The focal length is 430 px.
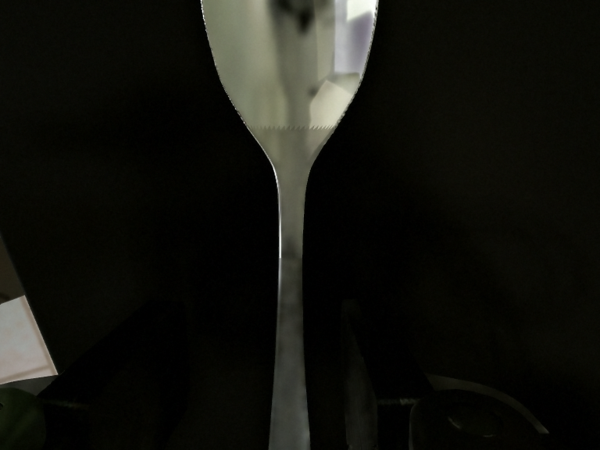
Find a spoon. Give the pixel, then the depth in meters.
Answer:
(320, 44), 0.089 meters

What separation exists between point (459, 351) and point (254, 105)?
7.4 cm

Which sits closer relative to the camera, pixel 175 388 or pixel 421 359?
pixel 175 388

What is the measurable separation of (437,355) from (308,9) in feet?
0.272

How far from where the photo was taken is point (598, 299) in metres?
0.100

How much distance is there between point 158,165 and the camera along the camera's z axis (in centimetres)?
9.5

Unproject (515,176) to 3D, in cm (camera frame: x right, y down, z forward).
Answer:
(4.8, -1.1, 9.6)

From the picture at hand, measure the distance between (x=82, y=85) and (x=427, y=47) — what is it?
0.075 m

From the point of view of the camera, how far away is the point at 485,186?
0.096 metres

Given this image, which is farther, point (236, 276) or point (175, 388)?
point (236, 276)

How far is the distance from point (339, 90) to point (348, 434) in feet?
0.212

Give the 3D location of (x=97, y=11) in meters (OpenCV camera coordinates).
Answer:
(-0.043, -0.045, 0.090)

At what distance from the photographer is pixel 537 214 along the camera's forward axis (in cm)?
9.7

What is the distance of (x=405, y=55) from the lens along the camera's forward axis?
9.2cm

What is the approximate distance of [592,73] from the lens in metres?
0.093

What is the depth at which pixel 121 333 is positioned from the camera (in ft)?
0.216

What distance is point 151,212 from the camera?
9.6cm
